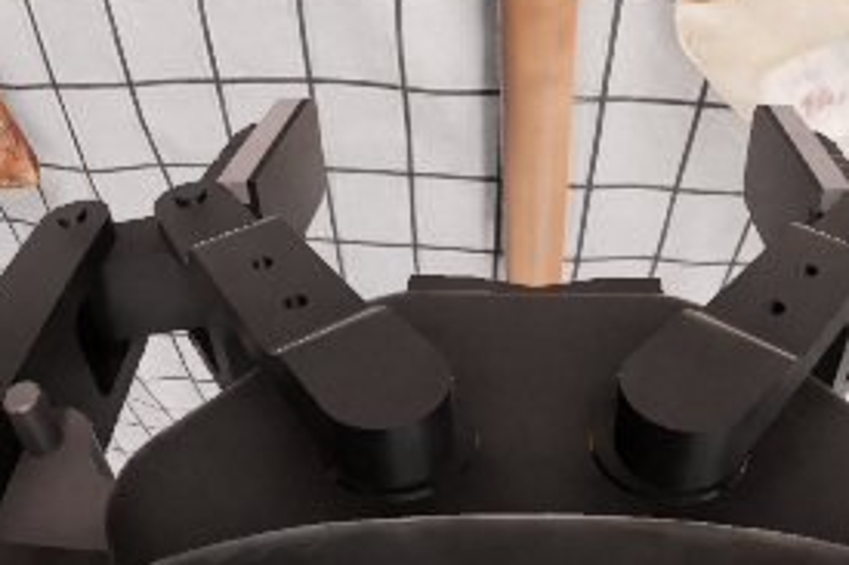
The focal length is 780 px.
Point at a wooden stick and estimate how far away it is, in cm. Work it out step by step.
Pixel: (538, 81)
Endpoints: (497, 10), (576, 10)
Size in the image = 576 - 497 = 79 px
True size: about 2.5 cm
Depth = focal length * true size / size in the image = 780 * 2.5 / 79 = 24.7 cm
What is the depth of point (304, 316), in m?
0.076
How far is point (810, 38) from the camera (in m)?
0.235
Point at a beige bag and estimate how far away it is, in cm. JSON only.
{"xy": [791, 32], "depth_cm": 23.5}
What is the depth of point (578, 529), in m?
0.032
